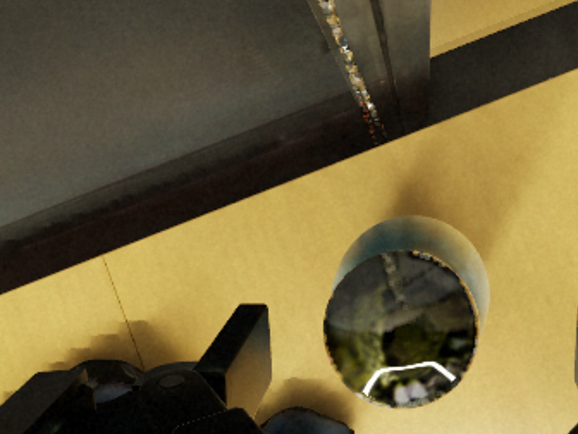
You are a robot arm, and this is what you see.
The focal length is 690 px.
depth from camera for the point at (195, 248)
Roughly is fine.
46 centimeters.
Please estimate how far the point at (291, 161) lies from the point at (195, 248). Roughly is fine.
24 centimeters.
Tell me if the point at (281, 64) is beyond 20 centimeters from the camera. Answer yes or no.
Yes.
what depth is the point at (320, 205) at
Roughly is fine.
44 centimeters.
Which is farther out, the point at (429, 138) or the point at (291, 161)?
The point at (291, 161).
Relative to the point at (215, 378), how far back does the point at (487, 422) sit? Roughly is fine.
27 centimeters.
